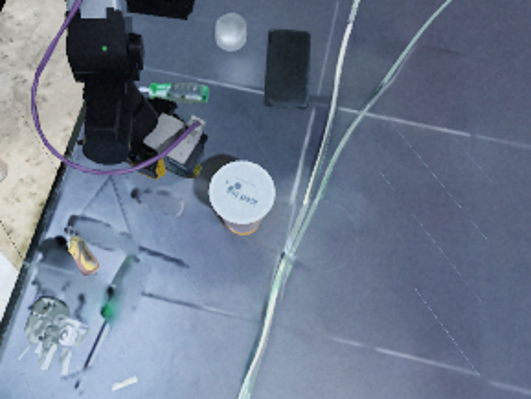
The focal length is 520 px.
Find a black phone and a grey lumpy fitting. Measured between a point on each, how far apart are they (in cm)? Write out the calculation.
Black phone: at (291, 85), depth ≈ 91.2 cm
Grey lumpy fitting: at (50, 319), depth ≈ 73.9 cm
Gap in the image plane ≈ 51.5 cm
Depth gap = 91.2 - 73.9 = 17.3 cm
Distance = sqrt(gap in the image plane^2 + depth gap^2) = sqrt(51.5^2 + 17.3^2) = 54.3 cm
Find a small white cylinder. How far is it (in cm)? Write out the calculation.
Location: (225, 26)
Opposite edges: (231, 13), (231, 51)
Span in the image = 51 - 13 = 38 px
Real span ≈ 6.7 cm
Distance = focal length * real span / span in the image = 520 * 6.7 / 38 = 91.7 cm
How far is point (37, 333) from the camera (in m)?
0.76
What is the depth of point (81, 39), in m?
0.59
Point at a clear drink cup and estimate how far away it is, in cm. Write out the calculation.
Location: (250, 201)
Opposite edges: (218, 171), (264, 216)
Span in the image = sqrt((264 - 218)^2 + (216 - 171)^2) = 64 px
Real span ≈ 8.8 cm
Distance = focal length * real span / span in the image = 520 * 8.8 / 64 = 71.5 cm
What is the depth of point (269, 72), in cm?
92.2
